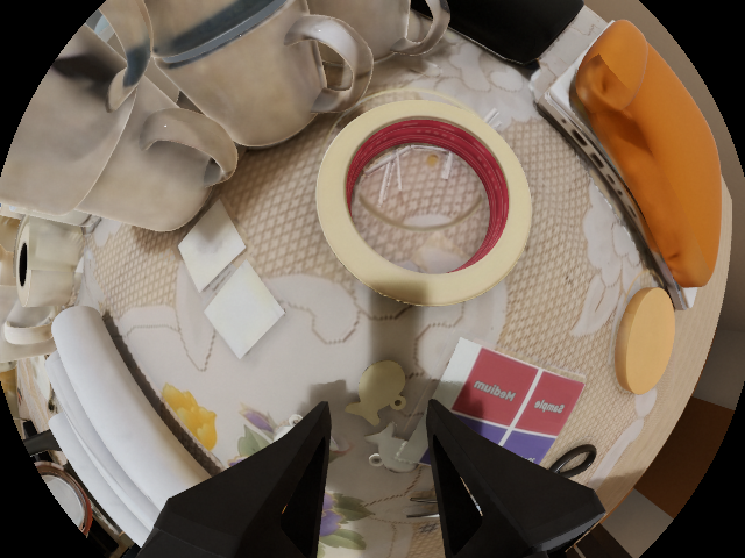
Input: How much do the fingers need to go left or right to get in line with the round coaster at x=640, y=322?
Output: Right: 7.7 inches
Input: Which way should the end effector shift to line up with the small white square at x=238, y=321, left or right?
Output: Left
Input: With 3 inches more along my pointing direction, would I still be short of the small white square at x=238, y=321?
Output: No
